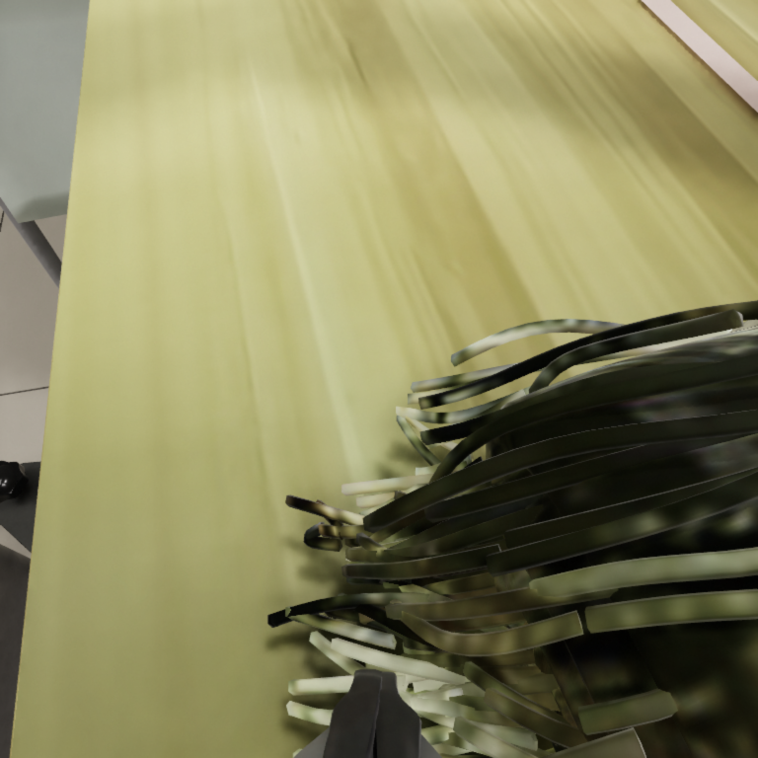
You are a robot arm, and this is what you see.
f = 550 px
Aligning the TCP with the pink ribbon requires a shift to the right.
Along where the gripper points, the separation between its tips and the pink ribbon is 335 millimetres.
